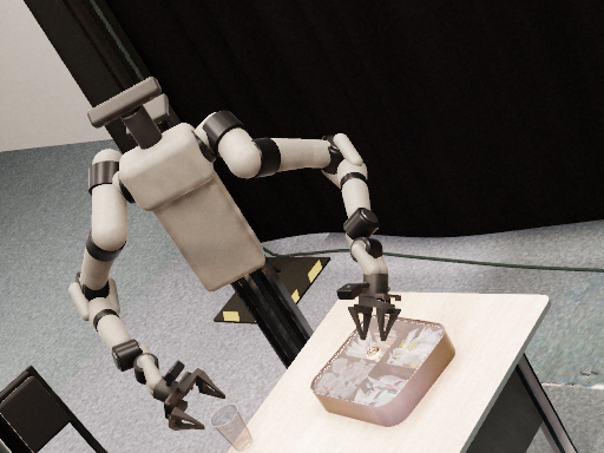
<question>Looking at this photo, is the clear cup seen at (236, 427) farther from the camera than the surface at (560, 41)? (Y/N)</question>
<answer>N</answer>
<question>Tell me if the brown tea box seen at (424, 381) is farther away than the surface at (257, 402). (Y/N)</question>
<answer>N</answer>
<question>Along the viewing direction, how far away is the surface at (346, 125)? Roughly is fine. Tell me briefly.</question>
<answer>From where the picture was taken, the surface at (346, 125) is about 4.2 m away.</answer>
